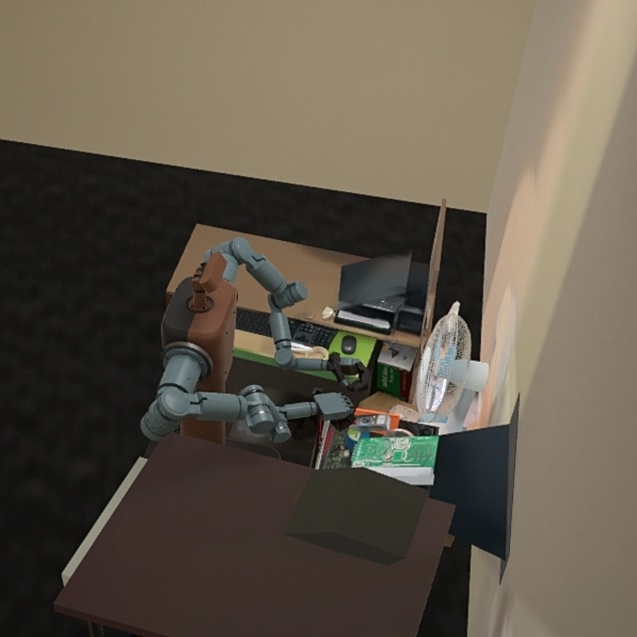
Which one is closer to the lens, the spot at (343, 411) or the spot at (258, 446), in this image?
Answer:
I'd say the spot at (343, 411).
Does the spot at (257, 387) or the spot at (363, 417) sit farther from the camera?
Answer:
That's the spot at (363, 417).
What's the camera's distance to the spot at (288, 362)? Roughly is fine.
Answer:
That's 11 ft.
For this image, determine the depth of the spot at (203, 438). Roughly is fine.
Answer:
That's 11 ft.
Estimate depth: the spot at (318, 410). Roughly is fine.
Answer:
10 ft, roughly.
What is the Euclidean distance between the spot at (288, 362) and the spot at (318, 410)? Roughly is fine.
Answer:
About 1 ft.
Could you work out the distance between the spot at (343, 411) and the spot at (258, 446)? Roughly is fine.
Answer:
Straight line: 2 ft.
